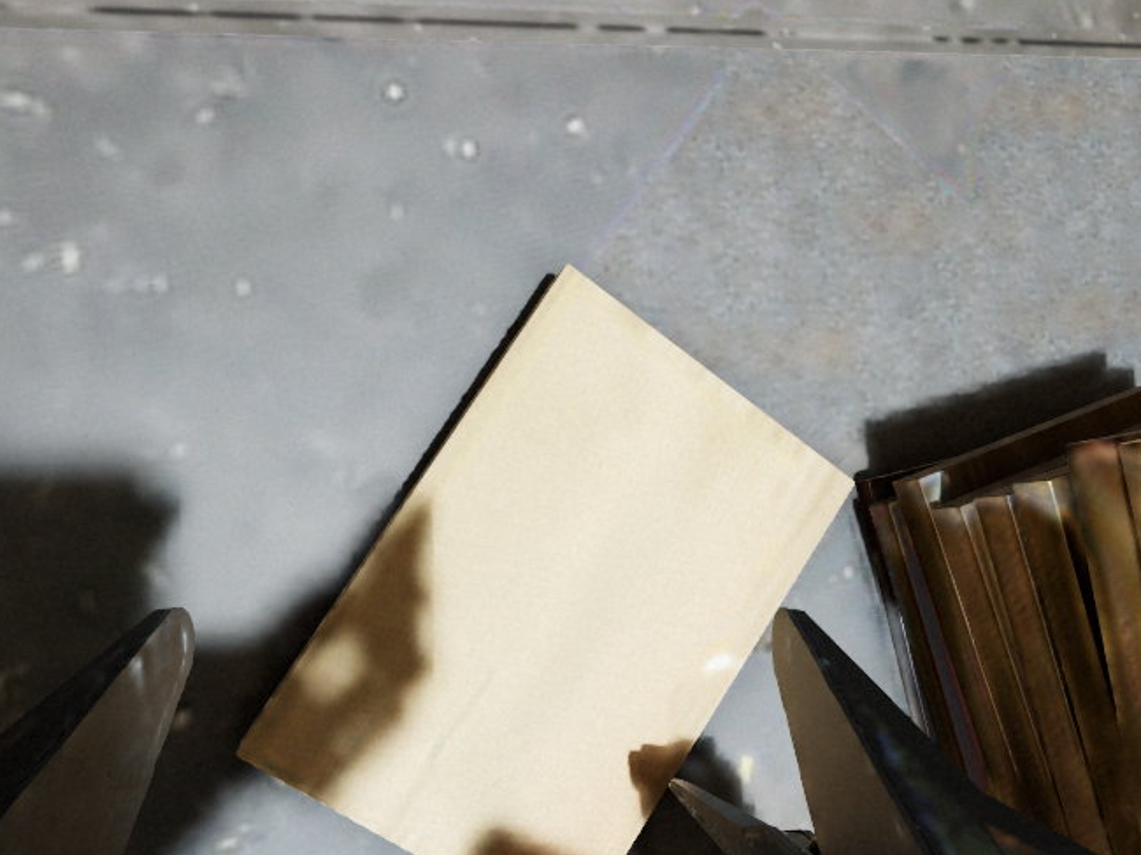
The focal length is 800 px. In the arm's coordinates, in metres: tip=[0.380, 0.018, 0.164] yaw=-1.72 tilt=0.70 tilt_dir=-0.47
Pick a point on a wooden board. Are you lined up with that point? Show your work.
Wooden board: pixel (515, 687)
Spot straight below the gripper: (388, 574)
Gap right in the picture ≈ 0.037 m
Gap up in the picture ≈ -0.033 m
Picture right, in the arm's axes = (cos(yaw), sin(yaw)) = (cos(-1.72), sin(-1.72)) = (-0.149, -0.989)
Picture up, in the arm's axes = (-sin(yaw), cos(yaw)) = (0.989, -0.149)
Move = gap right × picture right + gap up × picture up = 0.037 × (-0.149, -0.989) + (-0.033) × (0.989, -0.149) = (-0.038, -0.032) m
New position = tip + move = (0.380, 0.018) + (-0.038, -0.032) = (0.342, -0.014) m
Distance to move = √((-0.038)² + (-0.032)²) = 0.050 m
Lined up (within 0.02 m)? 0.050 ≥ 0.02, so no
